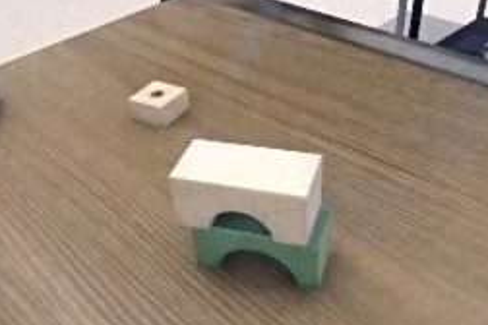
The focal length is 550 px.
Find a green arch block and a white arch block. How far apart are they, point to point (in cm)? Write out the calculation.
Green arch block: pixel (316, 252), depth ≈ 24.0 cm
White arch block: pixel (202, 175), depth ≈ 23.5 cm
Difference across the image ≈ 6.0 cm
Depth difference = 24.0 − 23.5 = 0.5 cm
Distance = √(difference across the image² + depth difference²) = √(6.0² + 0.5²) = 6.0 cm
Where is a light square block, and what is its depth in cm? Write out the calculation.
Position in the image: (157, 103)
Opposite edges: (136, 119), (182, 87)
Size in pixels = √((182 − 136)² + (119 − 87)²) = 56 px
Real size ≈ 3.9 cm
Depth = focal length × real size ÷ size in pixels = 550 × 3.9 ÷ 56 = 38.3 cm
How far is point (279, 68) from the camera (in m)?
0.428
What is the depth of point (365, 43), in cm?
45.5
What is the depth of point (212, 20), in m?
0.511
